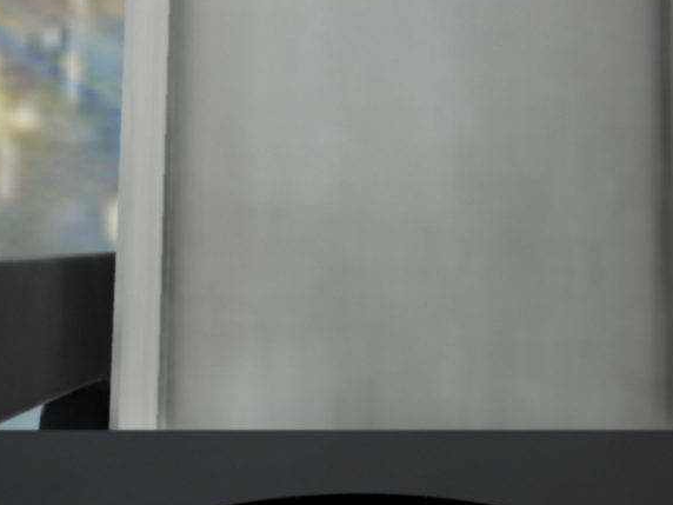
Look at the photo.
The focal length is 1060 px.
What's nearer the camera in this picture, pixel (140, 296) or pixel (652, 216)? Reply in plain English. From the camera's viewpoint, the closer of pixel (140, 296) and pixel (652, 216) is pixel (140, 296).
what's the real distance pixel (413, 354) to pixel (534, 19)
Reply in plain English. Measured in 3D, the distance from pixel (413, 354) to pixel (534, 19) is 0.037 metres.
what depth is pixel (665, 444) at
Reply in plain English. Looking through the camera, pixel (665, 444) is about 0.018 metres away.
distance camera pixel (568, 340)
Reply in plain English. The image puts pixel (568, 340) at a depth of 0.107 metres.
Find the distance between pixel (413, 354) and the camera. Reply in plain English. Looking through the camera, pixel (413, 354) is about 0.106 metres away.
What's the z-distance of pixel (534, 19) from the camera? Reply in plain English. The image puts pixel (534, 19) at a depth of 0.110 metres.
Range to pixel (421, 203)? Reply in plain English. The camera sees pixel (421, 203) at a depth of 0.107 metres.
